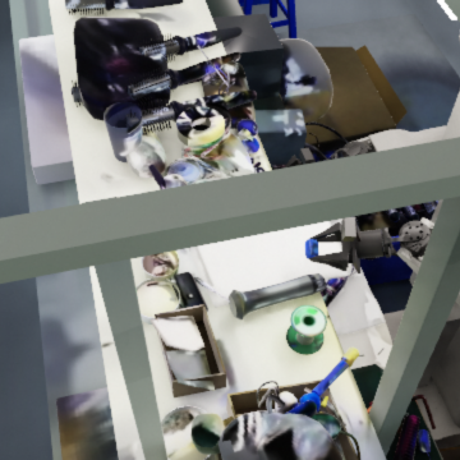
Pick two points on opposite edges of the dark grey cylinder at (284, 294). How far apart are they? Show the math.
Actual span ≈ 21.5 cm
Edge pixels: (230, 306), (324, 286)
Apparent span = √((324 - 230)² + (306 - 286)²) = 96 px
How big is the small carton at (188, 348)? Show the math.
Actual span ≈ 17.5 cm
Edge pixels: (177, 309), (201, 392)
Apparent span = √((201 - 177)² + (392 - 309)²) = 86 px
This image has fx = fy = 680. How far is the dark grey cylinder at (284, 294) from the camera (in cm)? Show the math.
Distance from the camera = focal length · actual span / apparent span = 680 · 21.5 / 96 = 152.3 cm
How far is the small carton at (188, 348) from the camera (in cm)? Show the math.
Distance from the camera = focal length · actual span / apparent span = 680 · 17.5 / 86 = 138.4 cm
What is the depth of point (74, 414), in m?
1.809
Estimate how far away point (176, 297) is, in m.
1.473
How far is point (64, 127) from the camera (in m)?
2.361
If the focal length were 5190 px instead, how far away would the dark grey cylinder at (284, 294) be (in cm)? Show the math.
Distance from the camera = focal length · actual span / apparent span = 5190 · 21.5 / 96 = 1162.3 cm
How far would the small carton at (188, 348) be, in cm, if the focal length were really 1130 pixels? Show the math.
Distance from the camera = focal length · actual span / apparent span = 1130 · 17.5 / 86 = 229.9 cm
